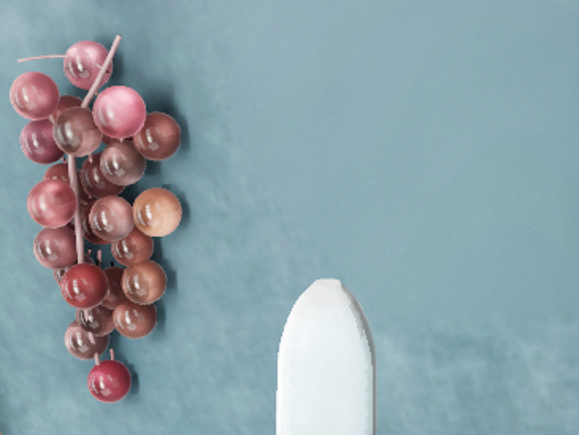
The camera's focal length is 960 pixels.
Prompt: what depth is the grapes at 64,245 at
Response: 41.0 centimeters

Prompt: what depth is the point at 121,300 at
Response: 41.8 centimeters

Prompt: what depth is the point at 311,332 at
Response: 13.9 centimeters

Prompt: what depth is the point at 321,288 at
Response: 14.1 centimeters

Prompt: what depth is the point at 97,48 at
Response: 39.5 centimeters

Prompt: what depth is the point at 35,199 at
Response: 38.1 centimeters

